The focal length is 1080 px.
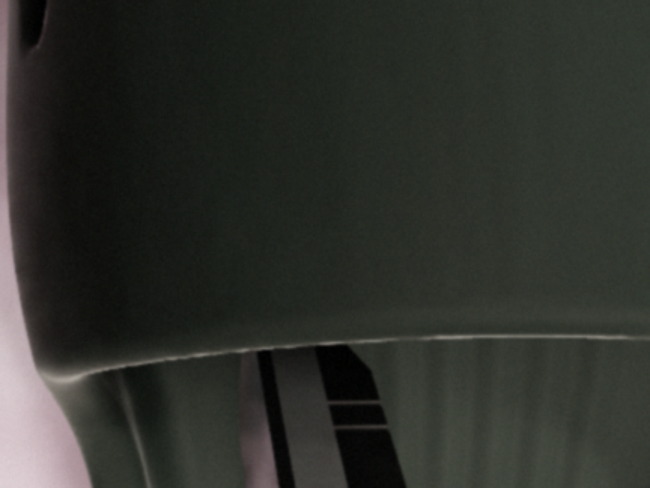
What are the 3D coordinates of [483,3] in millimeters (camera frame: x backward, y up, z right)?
(-88, 19, 12)

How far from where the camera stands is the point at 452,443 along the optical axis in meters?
0.165

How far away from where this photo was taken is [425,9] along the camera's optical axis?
87mm

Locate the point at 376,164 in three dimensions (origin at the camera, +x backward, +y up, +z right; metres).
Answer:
(-0.087, 0.006, 0.004)

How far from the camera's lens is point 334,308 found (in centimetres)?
8.7

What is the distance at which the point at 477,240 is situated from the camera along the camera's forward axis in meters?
0.087

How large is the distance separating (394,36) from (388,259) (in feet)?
0.057

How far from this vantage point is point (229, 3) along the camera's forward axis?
0.089 m

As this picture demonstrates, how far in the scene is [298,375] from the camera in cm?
11.8

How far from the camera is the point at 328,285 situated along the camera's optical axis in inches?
3.44

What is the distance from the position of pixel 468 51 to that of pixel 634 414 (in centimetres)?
9.6

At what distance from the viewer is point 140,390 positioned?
0.151 meters

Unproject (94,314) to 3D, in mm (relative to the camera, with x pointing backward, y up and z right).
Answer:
(-97, -6, -21)

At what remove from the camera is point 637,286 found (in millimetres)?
89
